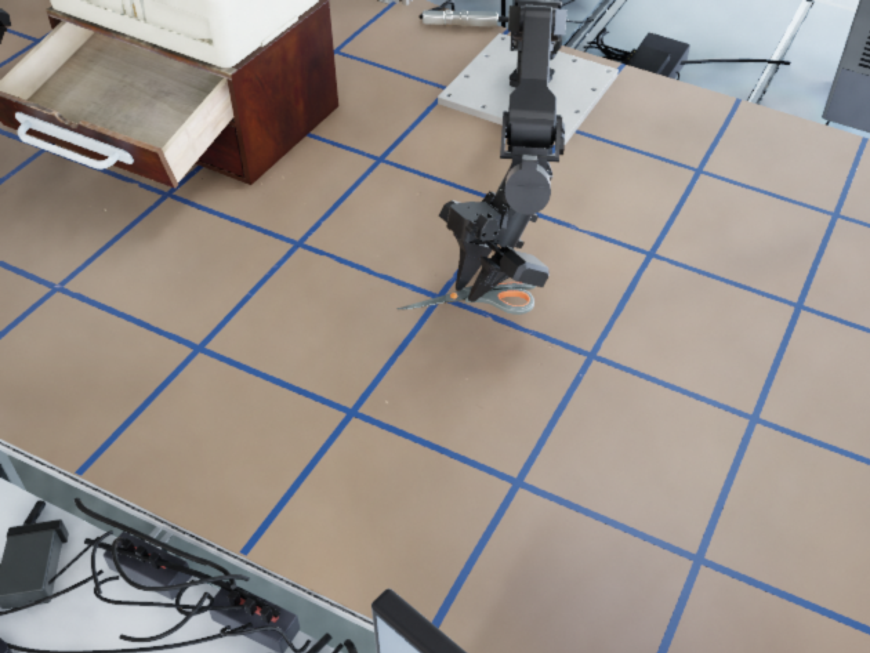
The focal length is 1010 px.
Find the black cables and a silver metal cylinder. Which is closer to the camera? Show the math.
Black cables: at (195, 573), depth ≈ 117.7 cm
Silver metal cylinder: at (475, 20), depth ≈ 196.4 cm
Depths: 117.7 < 196.4
Closer: black cables
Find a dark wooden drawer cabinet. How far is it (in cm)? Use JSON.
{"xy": [294, 97], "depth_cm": 163.5}
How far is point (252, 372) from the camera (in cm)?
135.0
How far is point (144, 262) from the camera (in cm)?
147.9
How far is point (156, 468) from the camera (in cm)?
123.7
